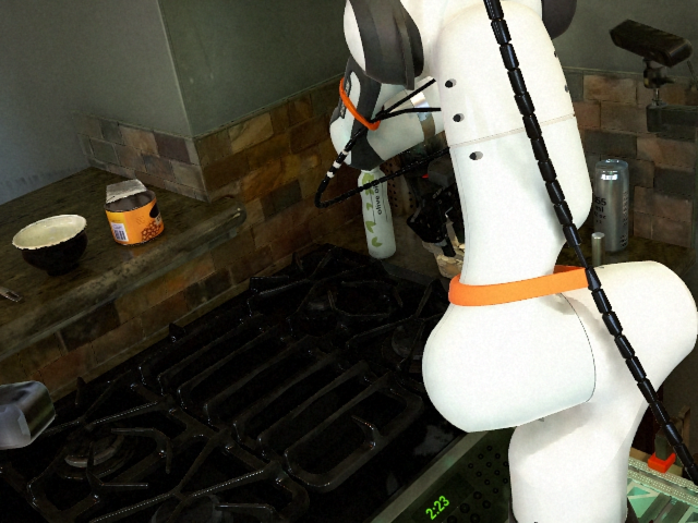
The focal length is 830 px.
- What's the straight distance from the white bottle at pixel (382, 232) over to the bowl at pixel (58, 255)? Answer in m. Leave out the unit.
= 0.57
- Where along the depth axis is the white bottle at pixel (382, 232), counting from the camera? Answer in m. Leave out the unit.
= 1.51
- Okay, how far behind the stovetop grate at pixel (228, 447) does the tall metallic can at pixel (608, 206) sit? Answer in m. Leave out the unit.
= 0.32
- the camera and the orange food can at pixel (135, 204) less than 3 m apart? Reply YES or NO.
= YES
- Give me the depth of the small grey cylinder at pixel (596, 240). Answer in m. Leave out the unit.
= 1.34
